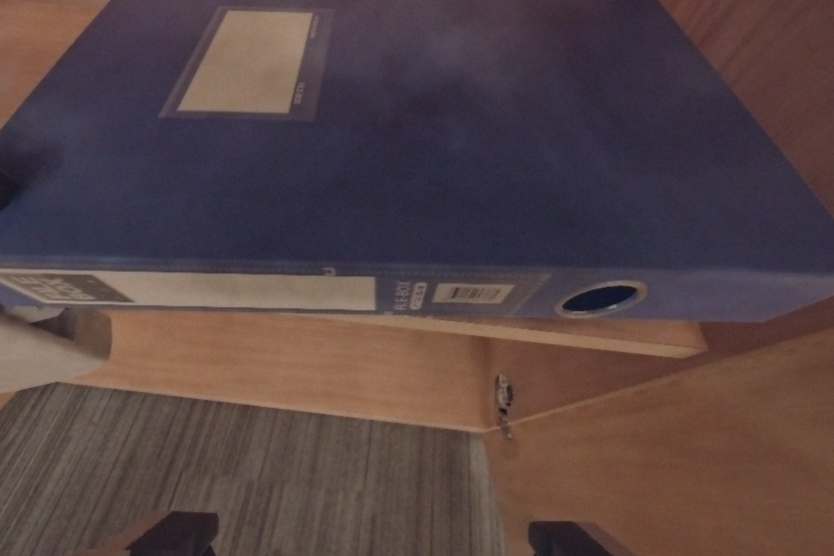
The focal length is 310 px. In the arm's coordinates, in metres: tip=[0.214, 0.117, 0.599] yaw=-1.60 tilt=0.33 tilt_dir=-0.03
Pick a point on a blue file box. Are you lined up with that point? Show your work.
Blue file box: at (389, 171)
Where the gripper would land: (373, 473)
Gap right in the image ≈ 0.002 m
Gap up in the image ≈ 0.113 m
Image right, in the arm's axes = (cos(yaw), sin(yaw)) = (cos(-1.60), sin(-1.60)) = (-0.029, -1.000)
Image up, in the arm's axes = (-sin(yaw), cos(yaw)) = (1.000, -0.029)
Move = gap right × image right + gap up × image up = 0.002 × (-0.029, -1.000) + 0.113 × (1.000, -0.029) = (0.113, -0.005) m
New position = tip + move = (0.214, 0.117) + (0.113, -0.005) = (0.327, 0.112) m
Length of the move = √(0.113² + (-0.005)²) = 0.113 m
Lined up (within 0.02 m)? 0.113 ≥ 0.02, so no
